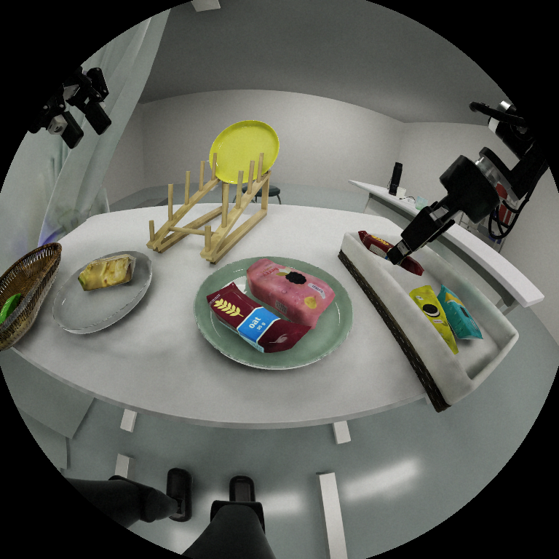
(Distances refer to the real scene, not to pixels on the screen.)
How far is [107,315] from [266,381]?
0.21 m

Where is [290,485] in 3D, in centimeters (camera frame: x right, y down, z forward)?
(3.9, 76.5, 46.5)

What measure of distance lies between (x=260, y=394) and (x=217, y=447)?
74.0 centimetres

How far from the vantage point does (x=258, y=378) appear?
16.3 cm

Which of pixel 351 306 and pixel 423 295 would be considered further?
pixel 423 295

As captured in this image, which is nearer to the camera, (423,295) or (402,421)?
(423,295)

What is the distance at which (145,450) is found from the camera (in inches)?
18.86

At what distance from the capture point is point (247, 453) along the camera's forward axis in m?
0.57

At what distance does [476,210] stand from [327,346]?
222mm

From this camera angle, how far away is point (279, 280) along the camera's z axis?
0.24 m

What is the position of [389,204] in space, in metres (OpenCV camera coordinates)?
(0.658, -0.452, 1.030)

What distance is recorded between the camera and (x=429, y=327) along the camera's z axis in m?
0.16

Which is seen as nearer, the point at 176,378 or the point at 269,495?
the point at 176,378

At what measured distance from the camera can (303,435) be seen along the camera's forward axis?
64.9cm

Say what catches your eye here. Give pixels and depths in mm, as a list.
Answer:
- brown wicker basket (54, 260): 197 mm
- wooden plate rack (223, 244): 323 mm
- pink snack bag (310, 295): 219 mm

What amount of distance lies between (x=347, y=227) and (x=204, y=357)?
472 mm

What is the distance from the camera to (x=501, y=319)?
0.552 feet

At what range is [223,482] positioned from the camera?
45.1 centimetres
